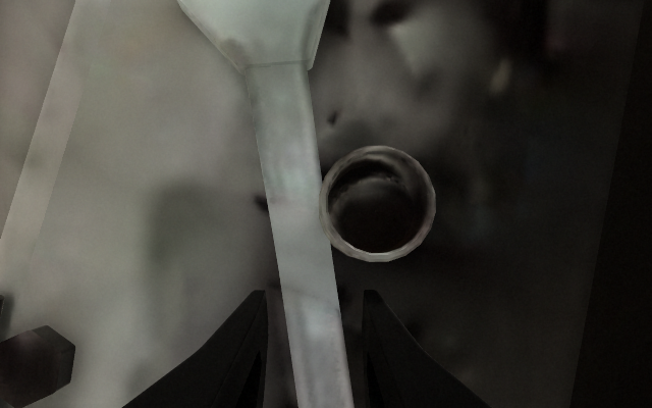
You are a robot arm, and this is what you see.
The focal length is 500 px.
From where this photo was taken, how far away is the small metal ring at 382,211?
13 cm

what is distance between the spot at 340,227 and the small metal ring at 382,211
1 cm

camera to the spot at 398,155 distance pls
11 cm

